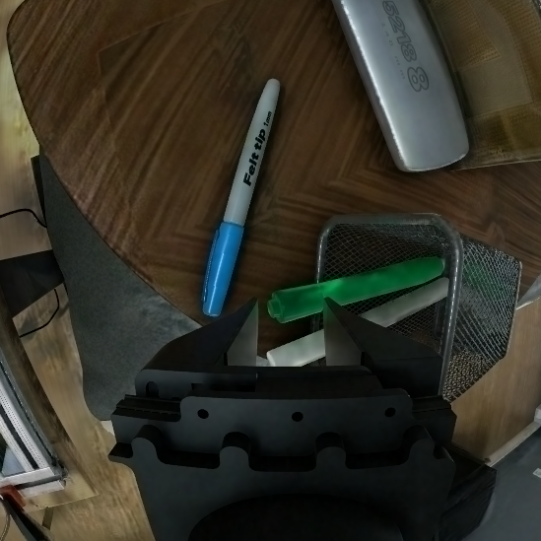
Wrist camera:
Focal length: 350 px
Q: Gripper needs to face the grey glasses case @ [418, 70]. What's the shift across and up/down? A rough figure will do.
A: 8 centimeters right, then 14 centimeters up.
Q: Gripper needs to face the felt-tip marker @ [266, 103]. What's the shift across and up/down? A rough figure will do.
A: 1 centimeter left, then 11 centimeters up.
Q: Gripper needs to face the surface at [259, 79]. What's the shift across and up/down? A rough figure will do.
A: 2 centimeters left, then 13 centimeters up.
Q: Gripper needs to face the surface at [96, 190]. What's the shift across and up/down? A rough figure will do.
A: 10 centimeters left, then 6 centimeters up.
Q: would 10 centimeters of forward travel leave the gripper short of the white marker @ [416, 299]
(Y/N)
A: N.
